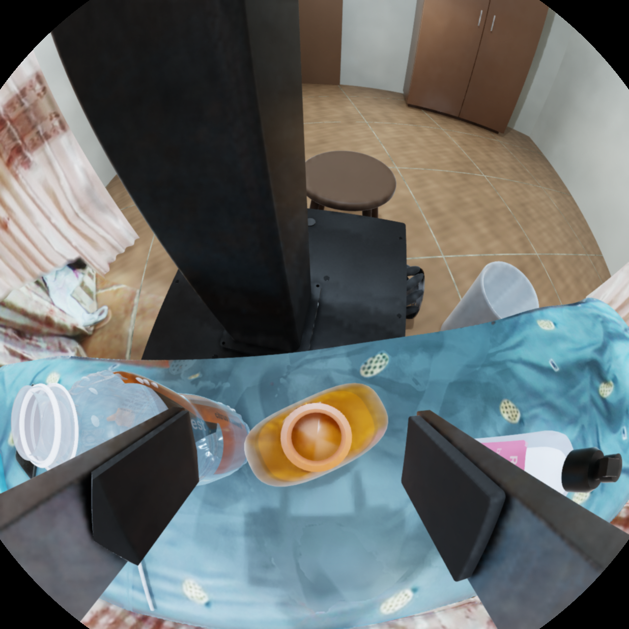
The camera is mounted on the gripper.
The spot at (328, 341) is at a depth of 0.514 metres.
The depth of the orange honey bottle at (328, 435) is 0.094 metres.
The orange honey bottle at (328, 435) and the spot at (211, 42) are 0.186 metres apart.
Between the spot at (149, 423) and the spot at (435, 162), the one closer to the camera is the spot at (149, 423).
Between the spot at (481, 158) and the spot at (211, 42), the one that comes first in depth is the spot at (211, 42).
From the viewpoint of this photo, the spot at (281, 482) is 0.096 metres away.
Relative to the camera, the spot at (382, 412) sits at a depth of 0.115 metres.
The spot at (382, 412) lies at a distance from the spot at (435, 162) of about 1.584 metres.
